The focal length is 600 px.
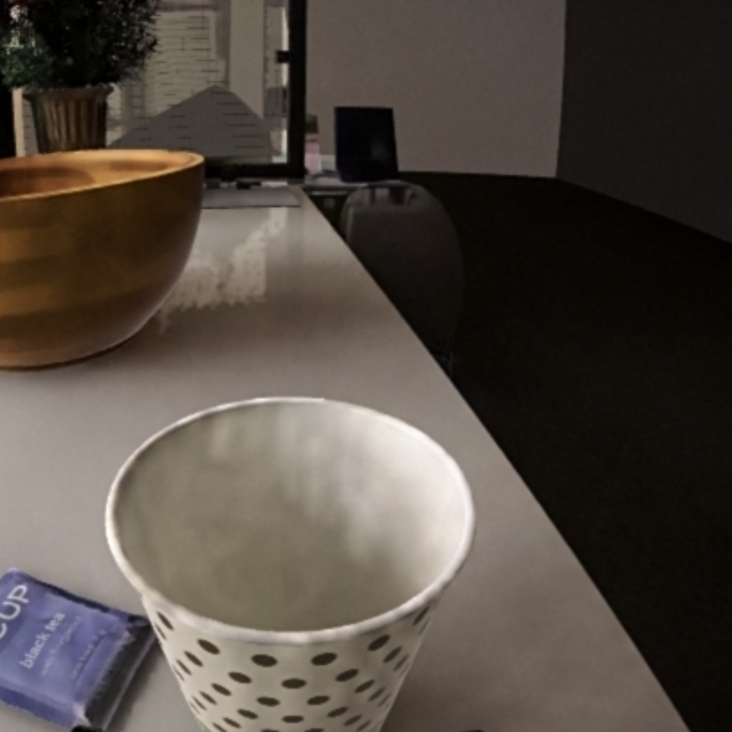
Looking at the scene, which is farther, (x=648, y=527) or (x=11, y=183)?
(x=648, y=527)

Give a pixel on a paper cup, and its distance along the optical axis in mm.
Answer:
(292, 680), 110 mm

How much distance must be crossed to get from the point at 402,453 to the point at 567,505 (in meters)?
1.591

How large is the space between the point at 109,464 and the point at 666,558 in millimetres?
1513

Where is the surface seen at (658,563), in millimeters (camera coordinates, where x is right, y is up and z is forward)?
(776, -522, 1386)

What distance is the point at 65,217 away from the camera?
1.062ft

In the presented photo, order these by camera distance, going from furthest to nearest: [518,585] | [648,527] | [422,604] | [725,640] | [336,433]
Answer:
[648,527] > [725,640] > [518,585] > [336,433] > [422,604]

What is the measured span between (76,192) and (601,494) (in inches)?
65.65

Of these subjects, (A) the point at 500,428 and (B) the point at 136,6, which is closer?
(B) the point at 136,6

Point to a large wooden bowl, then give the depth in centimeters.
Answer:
[15, 256], 31.7 centimeters

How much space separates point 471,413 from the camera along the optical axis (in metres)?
0.405

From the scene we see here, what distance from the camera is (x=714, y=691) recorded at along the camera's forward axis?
1.012 meters

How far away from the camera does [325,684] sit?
0.114m

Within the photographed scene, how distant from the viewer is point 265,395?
0.411 m

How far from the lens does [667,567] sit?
1.372 meters

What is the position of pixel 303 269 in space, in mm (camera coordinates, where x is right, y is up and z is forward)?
(-72, 112, 679)

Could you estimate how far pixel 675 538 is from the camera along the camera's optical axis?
4.829ft

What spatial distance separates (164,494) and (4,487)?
20.0cm

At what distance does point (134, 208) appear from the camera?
1.175 feet

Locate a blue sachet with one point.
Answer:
(11,640)
